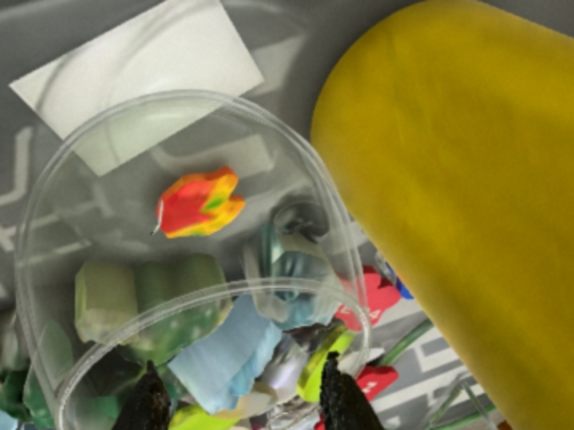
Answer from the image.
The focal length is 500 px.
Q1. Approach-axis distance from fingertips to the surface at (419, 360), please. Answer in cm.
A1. 10.4

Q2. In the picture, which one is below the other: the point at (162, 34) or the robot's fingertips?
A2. the robot's fingertips

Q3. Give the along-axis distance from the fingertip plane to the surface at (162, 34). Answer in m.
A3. 0.073

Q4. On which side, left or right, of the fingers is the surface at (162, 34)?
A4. left

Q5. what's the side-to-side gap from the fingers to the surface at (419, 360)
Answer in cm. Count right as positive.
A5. +10.4

